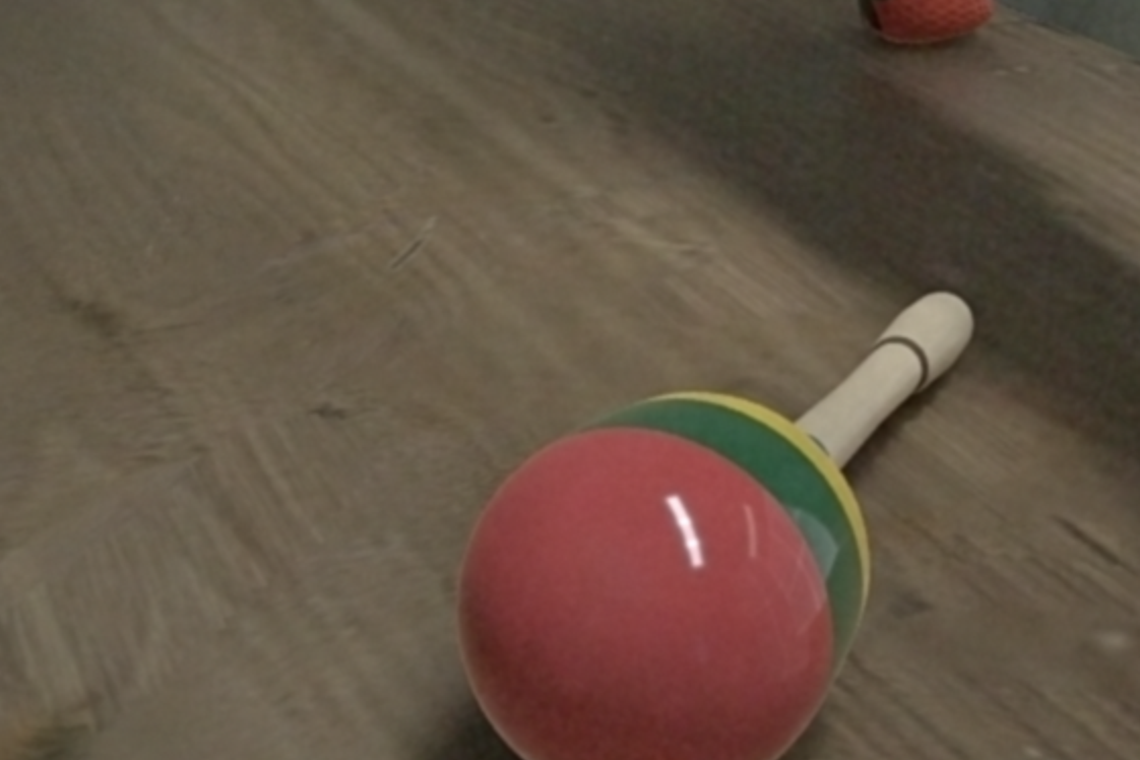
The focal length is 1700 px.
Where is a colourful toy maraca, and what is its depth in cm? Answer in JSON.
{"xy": [655, 622], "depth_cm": 22.0}
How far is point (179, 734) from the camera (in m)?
0.266
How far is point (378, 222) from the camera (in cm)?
45.4
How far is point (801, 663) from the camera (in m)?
0.231
